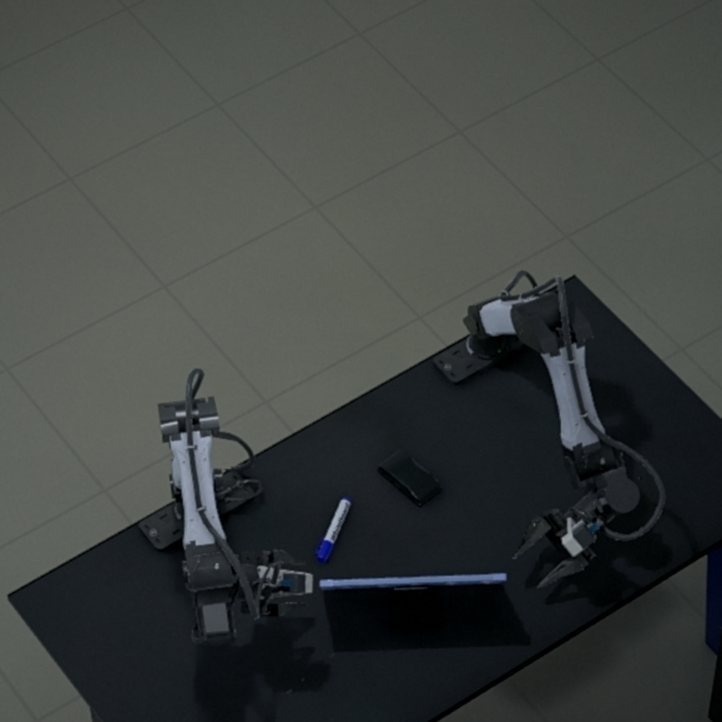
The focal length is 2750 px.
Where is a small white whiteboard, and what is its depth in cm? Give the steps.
Position in the image: (337, 584)
Endpoints: (319, 585), (506, 578)
Apparent span = √((506 - 319)² + (585 - 578)²) = 187 px
Actual span ≈ 29.8 cm
Distance = focal length × actual span / apparent span = 2750 × 29.8 / 187 = 438.2 cm
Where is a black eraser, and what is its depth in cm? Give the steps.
Position in the image: (414, 483)
Endpoints: (387, 458), (432, 497)
Apparent span = √((432 - 387)² + (497 - 458)²) = 60 px
Actual span ≈ 10.6 cm
Distance = focal length × actual span / apparent span = 2750 × 10.6 / 60 = 485.8 cm
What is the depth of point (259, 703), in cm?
445.3
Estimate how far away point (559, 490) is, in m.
4.71
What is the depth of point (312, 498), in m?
4.71
